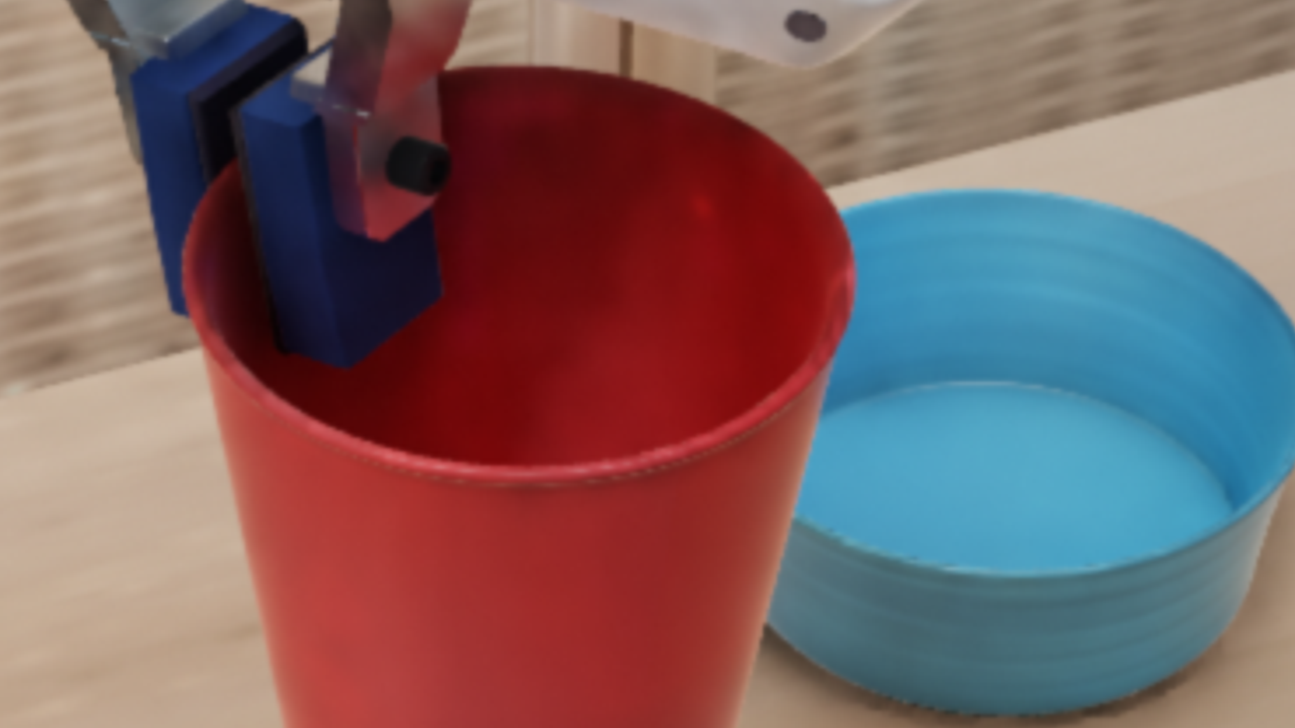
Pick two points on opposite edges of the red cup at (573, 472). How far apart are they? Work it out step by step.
True span ≈ 6.9 cm
Opposite edges: (245, 547), (818, 417)
Apparent span = √((818 − 245)² + (547 − 417)²) = 588 px
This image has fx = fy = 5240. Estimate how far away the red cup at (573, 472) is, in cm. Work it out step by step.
Distance from the camera = focal length × true span ÷ apparent span = 5240 × 6.9 ÷ 588 = 61.5 cm
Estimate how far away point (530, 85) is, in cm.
63.7
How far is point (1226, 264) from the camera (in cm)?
101.4
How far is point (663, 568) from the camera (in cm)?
59.4
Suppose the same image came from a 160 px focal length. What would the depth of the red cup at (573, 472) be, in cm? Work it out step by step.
Distance from the camera = focal length × true span ÷ apparent span = 160 × 6.9 ÷ 588 = 1.9 cm
